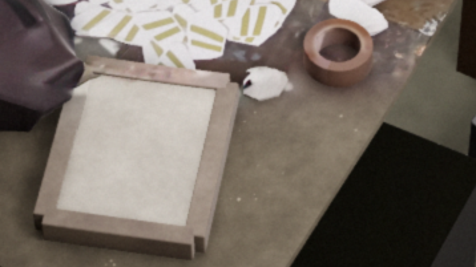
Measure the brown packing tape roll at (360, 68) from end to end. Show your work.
True span: about 12.6 cm
Edges: (337, 18), (337, 87)
Apparent span = 87 - 18 = 69 px
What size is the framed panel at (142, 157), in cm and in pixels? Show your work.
True span: about 29.6 cm
Edges: (53, 138), (222, 175)
Apparent span = sqrt((222 - 53)^2 + (175 - 138)^2) = 173 px
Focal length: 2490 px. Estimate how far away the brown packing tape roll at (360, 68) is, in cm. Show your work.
Depth = focal length * true span / apparent span = 2490 * 12.6 / 69 = 454.7 cm
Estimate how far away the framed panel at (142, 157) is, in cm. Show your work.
Depth = focal length * true span / apparent span = 2490 * 29.6 / 173 = 426.0 cm
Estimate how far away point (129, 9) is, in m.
4.440
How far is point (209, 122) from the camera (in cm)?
423.5
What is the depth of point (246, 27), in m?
4.420
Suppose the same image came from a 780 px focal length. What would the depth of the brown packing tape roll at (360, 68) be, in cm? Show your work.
Depth = focal length * true span / apparent span = 780 * 12.6 / 69 = 142.4 cm
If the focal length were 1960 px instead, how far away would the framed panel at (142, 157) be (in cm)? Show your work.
Depth = focal length * true span / apparent span = 1960 * 29.6 / 173 = 335.4 cm
